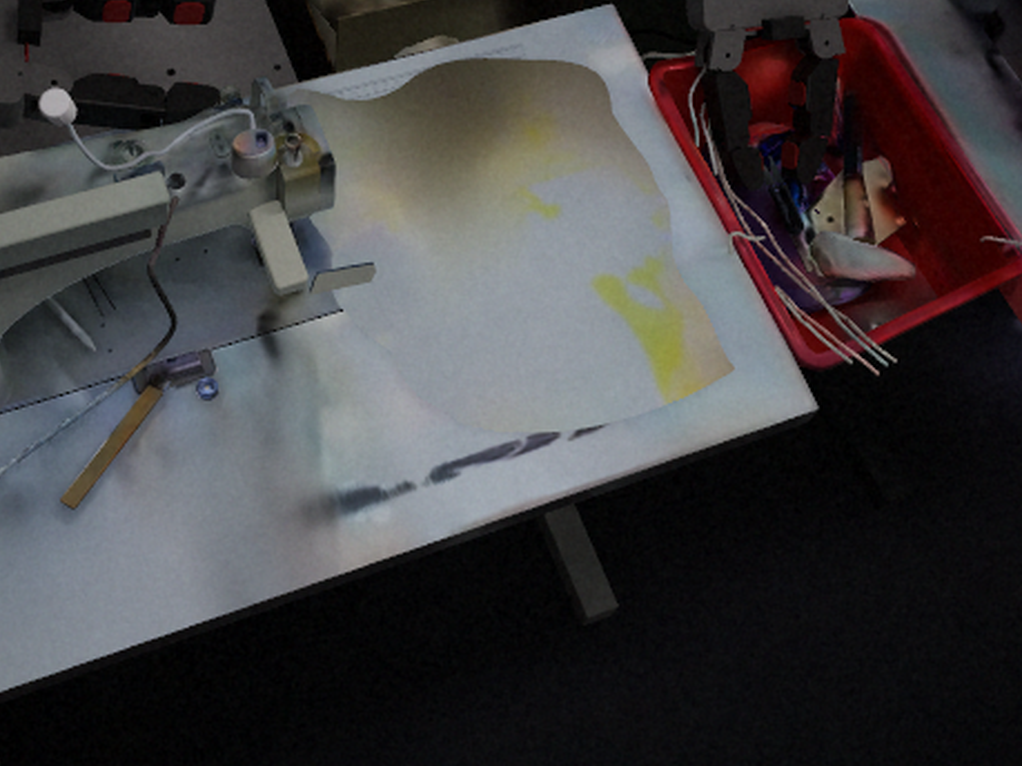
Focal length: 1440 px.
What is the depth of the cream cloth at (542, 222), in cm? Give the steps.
Physical span: about 37.4 cm
Edges: (338, 304), (654, 178)
Span in pixels = sqrt((654 - 338)^2 + (304 - 178)^2) = 340 px
Depth = focal length * physical span / span in pixels = 1440 * 37.4 / 340 = 158.4 cm
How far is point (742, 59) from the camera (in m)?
1.660
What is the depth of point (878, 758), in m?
2.023
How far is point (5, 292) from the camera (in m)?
1.238
